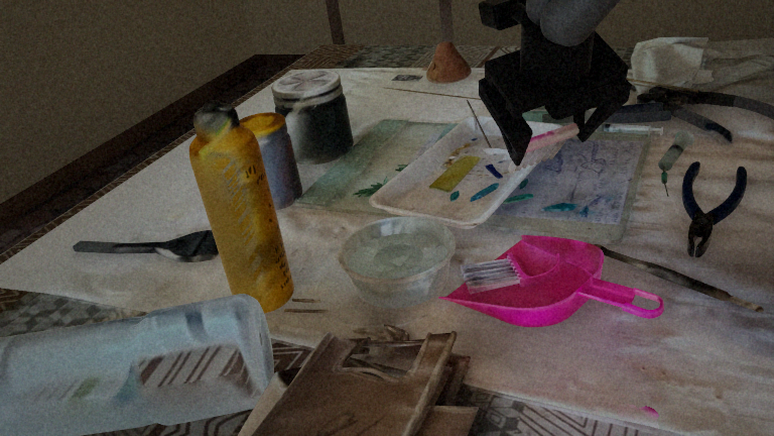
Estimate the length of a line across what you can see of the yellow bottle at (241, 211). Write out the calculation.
True size ~ 6.2 cm
Endpoints: (208, 220), (273, 203)
Apparent size = sqrt((273 - 208)**2 + (220 - 203)**2) = 67 px
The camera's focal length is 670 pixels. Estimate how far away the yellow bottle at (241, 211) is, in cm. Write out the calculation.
Depth = focal length * true size / apparent size = 670 * 6.2 / 67 = 62.0 cm
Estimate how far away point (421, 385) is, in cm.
51.1
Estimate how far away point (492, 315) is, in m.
0.61
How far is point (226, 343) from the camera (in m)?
0.51
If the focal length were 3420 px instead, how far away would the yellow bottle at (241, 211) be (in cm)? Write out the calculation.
Depth = focal length * true size / apparent size = 3420 * 6.2 / 67 = 316.5 cm
